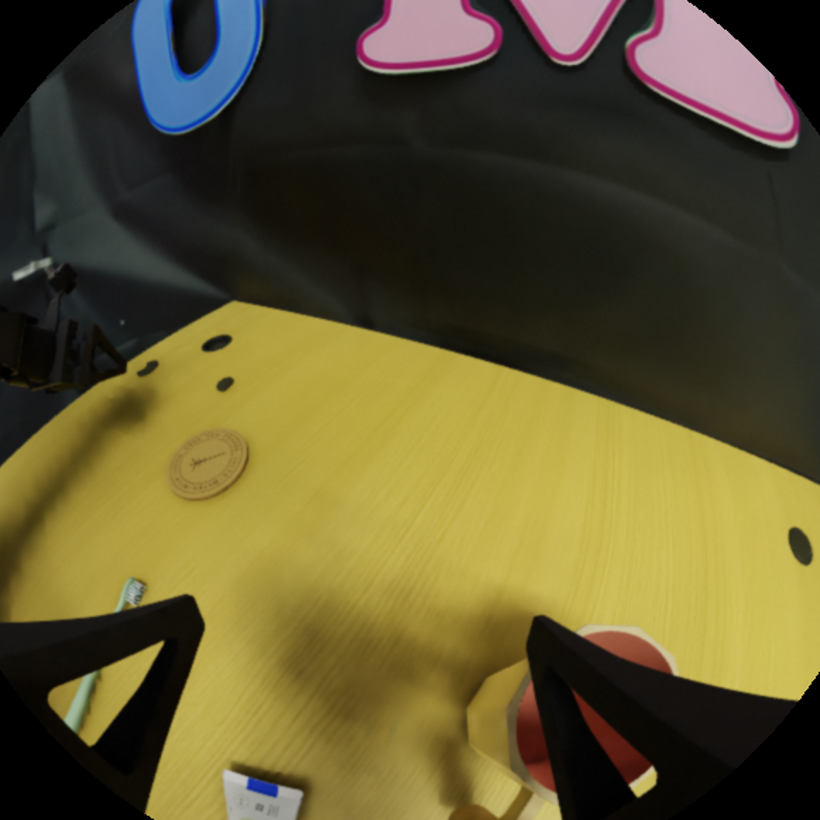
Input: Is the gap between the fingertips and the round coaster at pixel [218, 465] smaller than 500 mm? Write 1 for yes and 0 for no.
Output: 1
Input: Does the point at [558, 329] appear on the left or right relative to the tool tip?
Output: Right
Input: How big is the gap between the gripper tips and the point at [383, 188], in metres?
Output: Around 0.352 m
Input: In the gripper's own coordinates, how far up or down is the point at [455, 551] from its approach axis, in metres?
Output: 0.071 m down
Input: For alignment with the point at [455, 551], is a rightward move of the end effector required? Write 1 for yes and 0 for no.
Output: 1
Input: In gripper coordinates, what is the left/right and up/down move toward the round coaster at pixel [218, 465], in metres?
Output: 0.175 m to the left, then 0.026 m down
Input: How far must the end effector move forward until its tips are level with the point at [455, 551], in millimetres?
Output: Around 156 mm
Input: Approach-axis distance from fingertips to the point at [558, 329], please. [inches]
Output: Around 11.3 in
